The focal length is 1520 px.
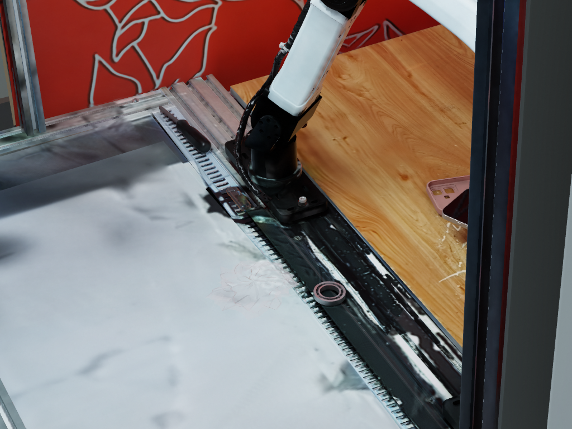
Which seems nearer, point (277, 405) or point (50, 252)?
point (277, 405)

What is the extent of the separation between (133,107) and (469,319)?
1.293 m

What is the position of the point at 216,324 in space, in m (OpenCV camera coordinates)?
(-0.087, 0.138, 1.907)

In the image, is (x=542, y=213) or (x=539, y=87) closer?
(x=539, y=87)

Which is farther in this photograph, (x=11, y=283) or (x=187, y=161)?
(x=187, y=161)

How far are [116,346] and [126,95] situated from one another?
1.904 feet

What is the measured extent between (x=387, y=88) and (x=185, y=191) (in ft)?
1.292

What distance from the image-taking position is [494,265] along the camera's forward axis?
3.437 ft

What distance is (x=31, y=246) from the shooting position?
204.6 centimetres

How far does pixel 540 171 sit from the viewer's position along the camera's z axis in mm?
960

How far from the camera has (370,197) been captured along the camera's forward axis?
2114 millimetres

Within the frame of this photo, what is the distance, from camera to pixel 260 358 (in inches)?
72.95

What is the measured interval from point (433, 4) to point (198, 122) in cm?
58.8

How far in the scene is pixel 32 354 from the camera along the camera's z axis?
6.143 feet

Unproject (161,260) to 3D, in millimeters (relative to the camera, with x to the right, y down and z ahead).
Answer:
(-165, 60, 2014)

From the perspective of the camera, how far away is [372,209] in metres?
2.091

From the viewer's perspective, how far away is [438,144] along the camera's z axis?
221.1 cm

